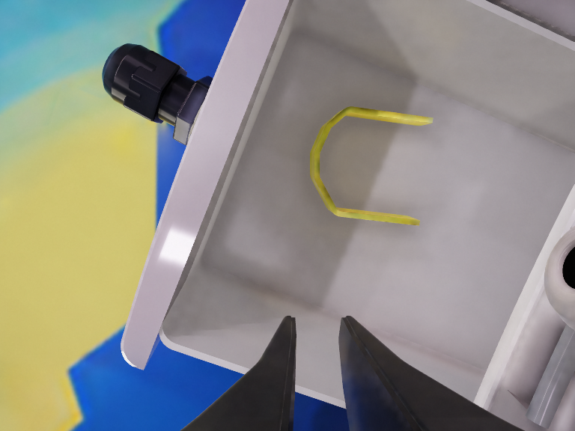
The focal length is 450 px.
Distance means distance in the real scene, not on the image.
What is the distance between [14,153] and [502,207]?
0.847 feet

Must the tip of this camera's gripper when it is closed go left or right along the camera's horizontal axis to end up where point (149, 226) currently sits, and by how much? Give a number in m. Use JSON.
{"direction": "left", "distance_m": 0.082}

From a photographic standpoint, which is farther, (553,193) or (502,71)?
(553,193)

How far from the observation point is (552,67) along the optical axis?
0.169 metres

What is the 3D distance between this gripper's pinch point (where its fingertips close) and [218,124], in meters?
0.071

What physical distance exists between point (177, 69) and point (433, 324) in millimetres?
186

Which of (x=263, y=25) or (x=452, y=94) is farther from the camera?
(x=452, y=94)

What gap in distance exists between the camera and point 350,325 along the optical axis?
0.112 meters

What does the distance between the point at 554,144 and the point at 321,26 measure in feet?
0.453

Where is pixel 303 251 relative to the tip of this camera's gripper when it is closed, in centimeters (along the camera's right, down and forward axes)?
(0.0, -1.2, 11.5)

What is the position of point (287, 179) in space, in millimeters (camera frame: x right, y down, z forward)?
(0, -19, 235)

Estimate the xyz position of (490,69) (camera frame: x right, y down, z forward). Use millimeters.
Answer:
(85, -61, 190)

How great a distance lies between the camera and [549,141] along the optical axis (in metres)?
0.241

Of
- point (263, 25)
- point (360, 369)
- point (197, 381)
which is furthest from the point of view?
point (197, 381)

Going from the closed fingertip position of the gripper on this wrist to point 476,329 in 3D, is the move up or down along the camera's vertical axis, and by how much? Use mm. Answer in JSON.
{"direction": "down", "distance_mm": 33}

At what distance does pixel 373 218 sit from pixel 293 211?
0.042 m

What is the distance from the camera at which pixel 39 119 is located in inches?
9.19

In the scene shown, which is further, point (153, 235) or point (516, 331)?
point (153, 235)

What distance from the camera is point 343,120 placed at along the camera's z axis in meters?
0.233

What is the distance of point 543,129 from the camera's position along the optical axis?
234 millimetres

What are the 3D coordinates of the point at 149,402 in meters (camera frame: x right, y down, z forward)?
(-0.078, 0.106, 0.256)

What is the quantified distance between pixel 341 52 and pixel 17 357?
0.238 m

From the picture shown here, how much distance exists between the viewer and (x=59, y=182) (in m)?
0.238

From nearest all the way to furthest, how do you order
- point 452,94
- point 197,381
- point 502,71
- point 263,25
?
point 263,25
point 502,71
point 452,94
point 197,381

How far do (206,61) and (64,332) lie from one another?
16.5 cm

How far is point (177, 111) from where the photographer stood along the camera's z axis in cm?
15.9

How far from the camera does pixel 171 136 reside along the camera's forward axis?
239mm
